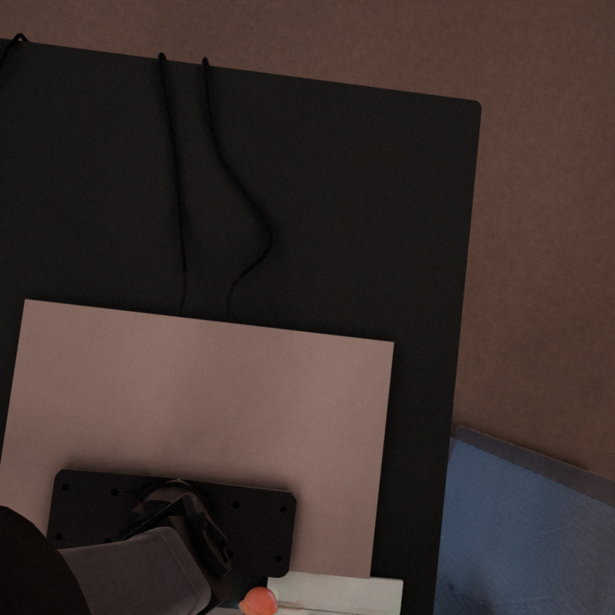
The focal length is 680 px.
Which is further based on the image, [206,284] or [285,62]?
[285,62]

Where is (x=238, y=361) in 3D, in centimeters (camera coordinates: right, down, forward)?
(-5.9, 4.7, 59.0)

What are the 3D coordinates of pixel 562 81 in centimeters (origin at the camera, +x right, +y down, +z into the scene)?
(51.5, -45.6, 138.1)

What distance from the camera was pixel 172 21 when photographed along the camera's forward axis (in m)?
1.352

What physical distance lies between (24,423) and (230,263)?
0.723 feet

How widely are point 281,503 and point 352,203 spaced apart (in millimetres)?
267

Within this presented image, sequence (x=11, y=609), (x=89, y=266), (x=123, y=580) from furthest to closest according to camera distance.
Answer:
1. (x=89, y=266)
2. (x=123, y=580)
3. (x=11, y=609)

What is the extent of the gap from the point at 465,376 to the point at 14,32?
43.50 inches

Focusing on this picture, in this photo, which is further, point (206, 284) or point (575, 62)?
point (575, 62)

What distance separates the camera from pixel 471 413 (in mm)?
1320

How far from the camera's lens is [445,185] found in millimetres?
621

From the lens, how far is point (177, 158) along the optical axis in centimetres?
61.1

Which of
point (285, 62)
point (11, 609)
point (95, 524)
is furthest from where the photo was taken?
point (285, 62)

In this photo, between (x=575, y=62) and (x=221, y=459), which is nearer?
(x=221, y=459)

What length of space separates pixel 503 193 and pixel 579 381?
399 mm

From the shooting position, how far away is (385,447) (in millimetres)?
600

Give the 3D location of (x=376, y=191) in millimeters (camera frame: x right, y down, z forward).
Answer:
(62, -105, 617)

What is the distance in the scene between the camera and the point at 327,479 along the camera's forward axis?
585mm

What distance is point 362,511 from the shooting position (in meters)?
0.585

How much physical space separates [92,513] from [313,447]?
0.190m

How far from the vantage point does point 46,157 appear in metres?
0.605

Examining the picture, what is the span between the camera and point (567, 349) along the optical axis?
4.393 feet

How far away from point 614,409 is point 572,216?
1.270ft
